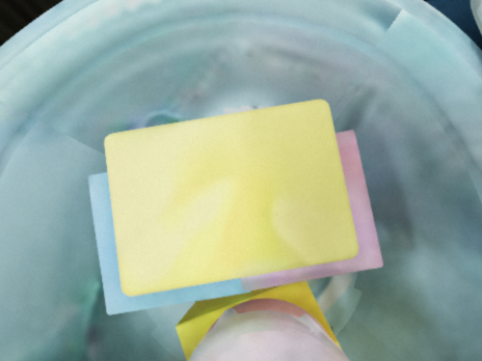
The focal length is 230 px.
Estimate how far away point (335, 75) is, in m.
0.120
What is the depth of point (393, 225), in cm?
14.5
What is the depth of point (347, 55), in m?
0.110
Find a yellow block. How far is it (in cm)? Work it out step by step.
Location: (223, 177)
Edge pixels: (113, 216), (343, 176)
Apparent span = √((343 − 113)² + (216 − 176)²) = 233 px
Actual span ≈ 10.1 cm
Depth = focal length × actual span ÷ apparent span = 230 × 10.1 ÷ 233 = 10.0 cm
